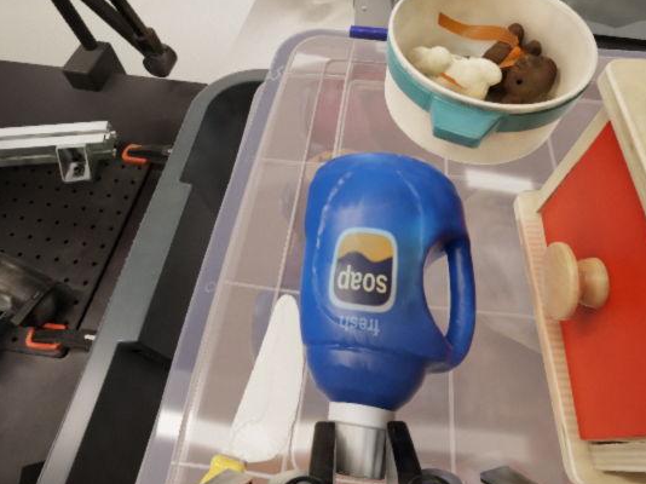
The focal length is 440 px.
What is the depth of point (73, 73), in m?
0.706
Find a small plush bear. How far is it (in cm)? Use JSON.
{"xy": [519, 88], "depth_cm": 29.0}
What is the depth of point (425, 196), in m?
0.180
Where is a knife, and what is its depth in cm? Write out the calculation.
Pixel: (257, 428)
Edge pixels: (251, 372), (299, 390)
Size in the image = sqrt((299 - 251)^2 + (390 - 372)^2) = 51 px
Physical size ≈ 2.4 cm
Depth = focal length * physical size / size in the image = 440 * 2.4 / 51 = 20.7 cm
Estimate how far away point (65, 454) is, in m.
0.257
